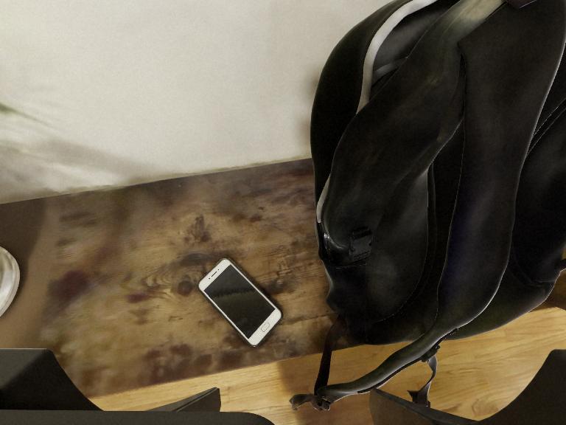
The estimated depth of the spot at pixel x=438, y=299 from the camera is 28.4 cm.
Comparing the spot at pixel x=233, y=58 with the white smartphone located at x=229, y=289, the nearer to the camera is the spot at pixel x=233, y=58.
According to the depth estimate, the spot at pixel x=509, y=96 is 17.6 cm from the camera.
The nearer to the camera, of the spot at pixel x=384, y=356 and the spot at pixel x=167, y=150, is the spot at pixel x=167, y=150.
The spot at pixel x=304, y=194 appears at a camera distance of 53.2 cm.
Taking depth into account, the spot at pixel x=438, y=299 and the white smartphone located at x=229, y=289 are 30.0 cm apart.
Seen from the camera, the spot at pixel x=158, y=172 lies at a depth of 56.2 cm.
